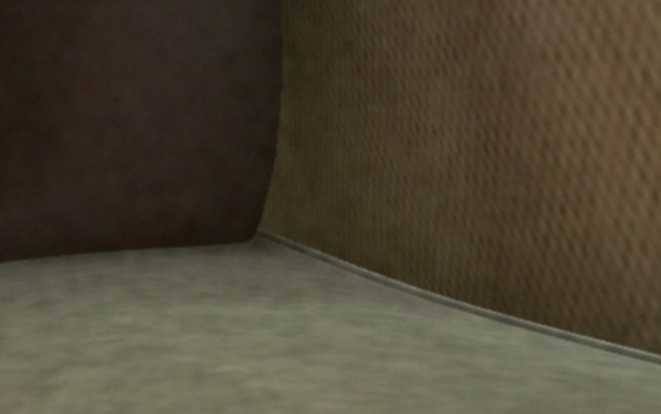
**Question:** Need the camera-distance difference: the spot at (170,287) minus the spot at (557,407). [inches]
**Answer:** From the viewpoint, the spot at (170,287) is farther than the spot at (557,407) by approximately 1.9 inches.

**Question:** Camera-to-spot at (422,294) range (inches)?
**Answer:** In camera coordinates, the spot at (422,294) has a depth of 6.0 inches.

**Question:** Camera-to-spot at (138,194) range (inches)?
**Answer:** The spot at (138,194) has a depth from the camera of 6.1 inches.

**Question:** Depth reading at the spot at (448,164) (inches)?
**Answer:** The spot at (448,164) appears at a camera distance of 9.2 inches.

